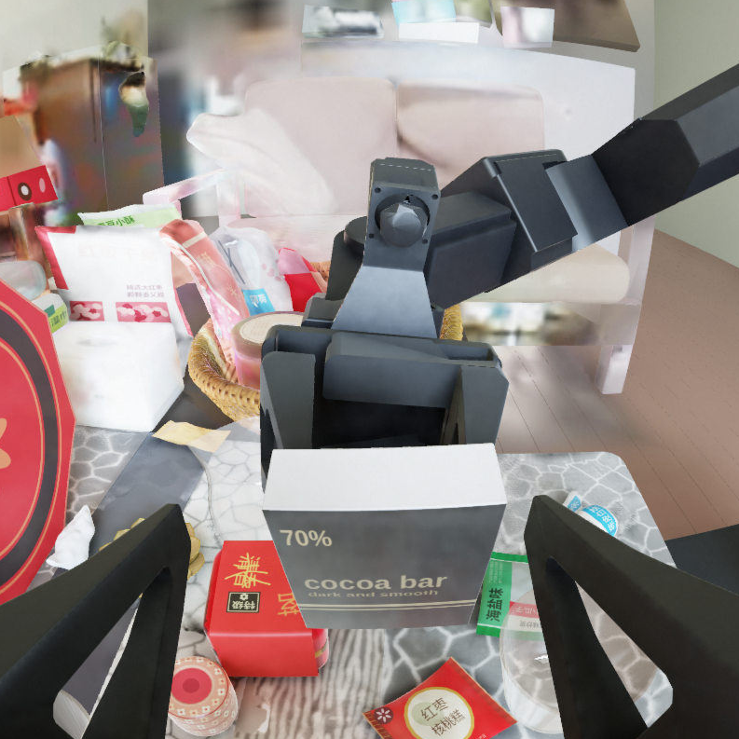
The cocoa bar box located at (372, 547) appears at a camera distance of 4.3 in.
The red snack packet located at (452, 725) appears at a camera distance of 9.1 in.
The surface at (371, 481) appears at a camera distance of 4.1 in.
The surface at (277, 641) appears at a camera distance of 9.9 in.
The surface at (460, 232) appears at a camera distance of 13.4 in.
